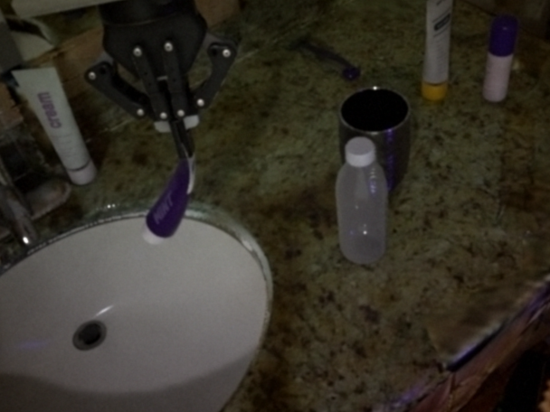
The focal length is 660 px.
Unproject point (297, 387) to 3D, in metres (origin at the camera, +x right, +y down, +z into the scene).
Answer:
(0.022, 0.177, 0.649)

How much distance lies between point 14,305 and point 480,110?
66.2cm

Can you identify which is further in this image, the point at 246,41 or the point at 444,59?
the point at 246,41

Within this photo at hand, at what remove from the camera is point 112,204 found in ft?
2.777

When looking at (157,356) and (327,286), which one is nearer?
(327,286)

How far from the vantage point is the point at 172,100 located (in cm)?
54.3

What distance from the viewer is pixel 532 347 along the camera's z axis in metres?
0.879

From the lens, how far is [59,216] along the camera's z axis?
84.4 centimetres

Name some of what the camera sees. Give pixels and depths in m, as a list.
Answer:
- faucet [11, 221]: 0.723 m
- toothpaste tube [175, 209]: 0.603 m
- white squeeze tube [434, 73]: 0.868 m
- clear bottle [369, 230]: 0.687 m

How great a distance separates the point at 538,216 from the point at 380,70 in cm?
33.0

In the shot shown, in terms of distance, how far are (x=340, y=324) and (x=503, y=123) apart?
1.193 feet

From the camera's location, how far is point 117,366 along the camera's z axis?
2.859 feet

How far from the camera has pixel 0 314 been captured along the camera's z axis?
0.848 m

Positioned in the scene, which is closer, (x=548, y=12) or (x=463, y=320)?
(x=463, y=320)

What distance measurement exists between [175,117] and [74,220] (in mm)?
346

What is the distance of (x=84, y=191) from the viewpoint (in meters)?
0.869

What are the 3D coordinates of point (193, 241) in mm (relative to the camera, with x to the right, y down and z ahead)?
(-109, 47, 880)

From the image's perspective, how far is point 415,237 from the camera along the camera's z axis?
75.2 centimetres
